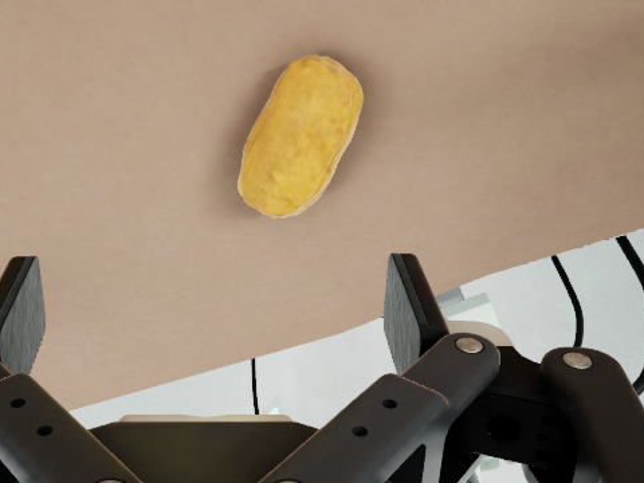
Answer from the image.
- in-plane offset from the tool axis to the surface at column 271, row 319: Right: 2.8 cm; down: 16.4 cm
- jaw alignment to the surface at column 340, row 396: Right: 8.2 cm; down: 26.1 cm
- the surface at column 340, row 396 distance along gripper axis: 28.9 cm
- the surface at column 271, row 319 approach depth from the jaw tips: 23.7 cm
